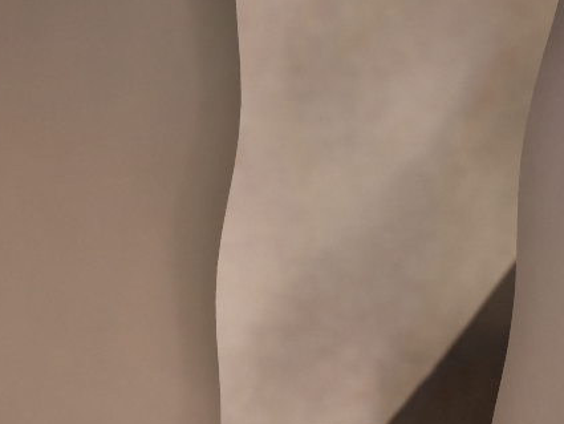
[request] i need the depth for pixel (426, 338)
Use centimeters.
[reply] 14.6
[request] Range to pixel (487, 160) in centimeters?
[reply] 13.6
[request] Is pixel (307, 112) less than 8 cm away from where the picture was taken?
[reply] No
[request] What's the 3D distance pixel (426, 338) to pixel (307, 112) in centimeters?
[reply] 5.0
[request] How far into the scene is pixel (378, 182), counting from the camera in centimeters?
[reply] 14.1
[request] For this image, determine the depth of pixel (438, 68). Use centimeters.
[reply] 13.4
